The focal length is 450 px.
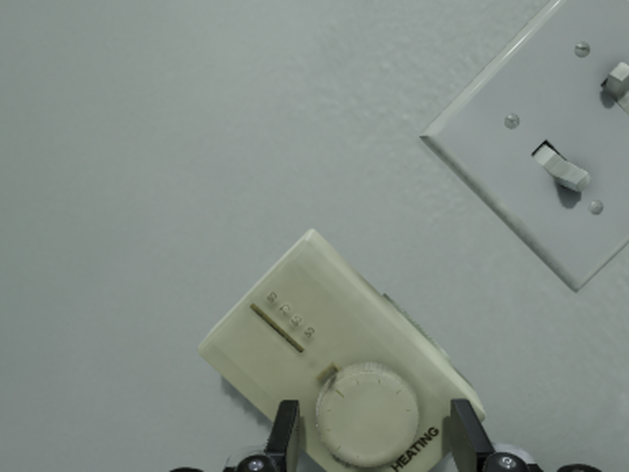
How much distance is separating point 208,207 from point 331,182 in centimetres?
6.3

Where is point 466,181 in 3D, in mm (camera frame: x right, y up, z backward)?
(75, 27, -215)

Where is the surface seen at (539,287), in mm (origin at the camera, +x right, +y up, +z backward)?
(116, -27, -220)

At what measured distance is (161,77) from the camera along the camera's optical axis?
0.737ft

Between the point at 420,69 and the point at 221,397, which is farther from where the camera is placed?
the point at 221,397

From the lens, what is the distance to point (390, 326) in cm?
18.9

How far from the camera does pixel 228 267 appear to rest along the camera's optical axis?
0.764 feet

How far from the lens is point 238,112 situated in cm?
22.3

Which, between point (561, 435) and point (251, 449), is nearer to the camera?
point (251, 449)

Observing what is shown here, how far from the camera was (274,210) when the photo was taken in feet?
0.746

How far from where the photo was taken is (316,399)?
0.194m

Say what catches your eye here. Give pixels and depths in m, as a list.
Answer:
- thermostat dial [366,428]: 0.186 m
- light switch toggle [575,181]: 0.196 m

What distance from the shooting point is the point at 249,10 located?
0.217m

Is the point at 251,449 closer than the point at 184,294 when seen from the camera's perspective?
Yes

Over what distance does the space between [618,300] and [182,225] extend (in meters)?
0.226

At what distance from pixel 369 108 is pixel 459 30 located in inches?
2.23

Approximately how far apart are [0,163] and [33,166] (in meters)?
0.016

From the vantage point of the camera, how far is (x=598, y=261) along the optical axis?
0.210 metres
